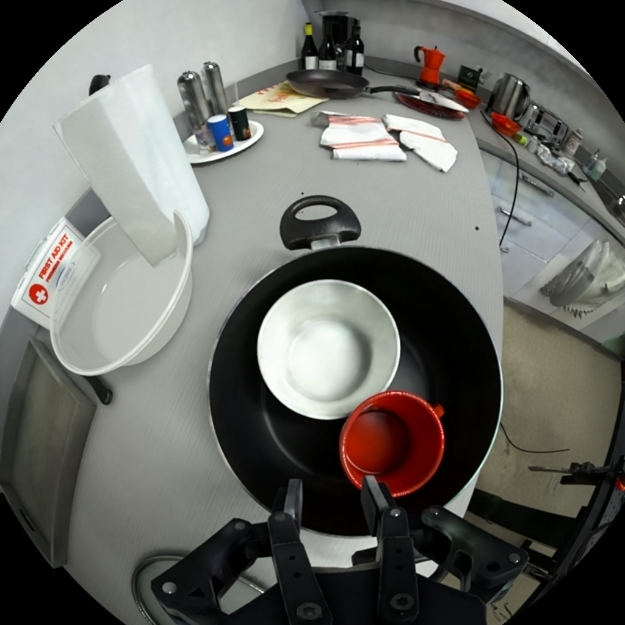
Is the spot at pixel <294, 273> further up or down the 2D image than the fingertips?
Up.
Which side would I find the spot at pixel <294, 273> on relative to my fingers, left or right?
Left.
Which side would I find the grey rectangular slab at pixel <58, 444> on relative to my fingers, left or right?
Left.
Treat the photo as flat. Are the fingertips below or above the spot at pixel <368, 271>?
Below.
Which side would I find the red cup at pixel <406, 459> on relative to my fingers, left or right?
Right.
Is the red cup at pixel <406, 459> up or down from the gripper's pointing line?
Down.
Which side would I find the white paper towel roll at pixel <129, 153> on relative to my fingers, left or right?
Left.
